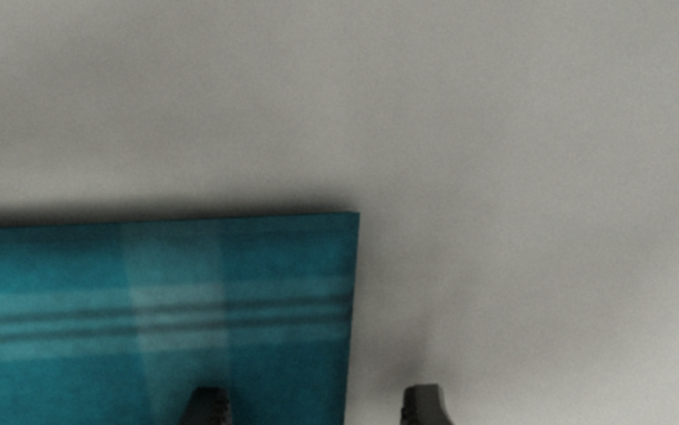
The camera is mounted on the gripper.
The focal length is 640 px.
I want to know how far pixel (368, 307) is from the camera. Estimated at 0.109m.
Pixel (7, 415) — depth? Its depth is about 0.105m.
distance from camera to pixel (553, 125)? Roughly 0.092m from the viewpoint.
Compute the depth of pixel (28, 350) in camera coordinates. It's about 0.097m away.
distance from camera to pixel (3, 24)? Estimated at 0.073m.
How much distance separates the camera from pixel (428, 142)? It's roughly 0.091m from the lens.
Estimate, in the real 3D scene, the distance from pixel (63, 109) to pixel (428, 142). Somewhere around 0.050m.
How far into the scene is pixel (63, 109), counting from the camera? It's about 0.080m away.
